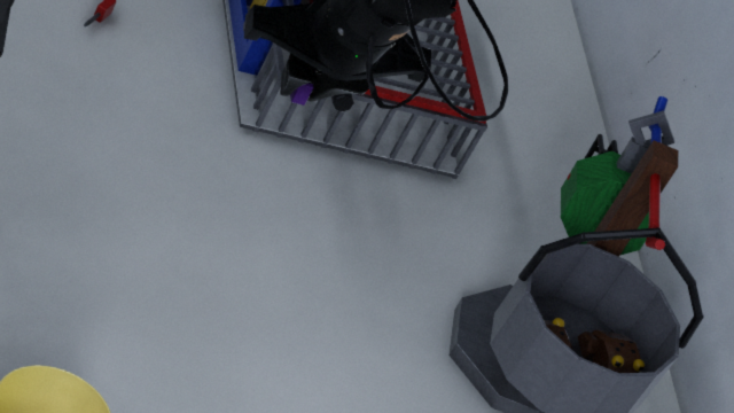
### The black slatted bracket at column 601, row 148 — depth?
roughly 1.79 m

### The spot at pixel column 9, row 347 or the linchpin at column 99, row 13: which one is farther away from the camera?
the linchpin at column 99, row 13

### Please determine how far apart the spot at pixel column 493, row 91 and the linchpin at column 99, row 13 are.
roughly 0.37 m

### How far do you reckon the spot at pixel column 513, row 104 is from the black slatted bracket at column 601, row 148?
roughly 0.30 m

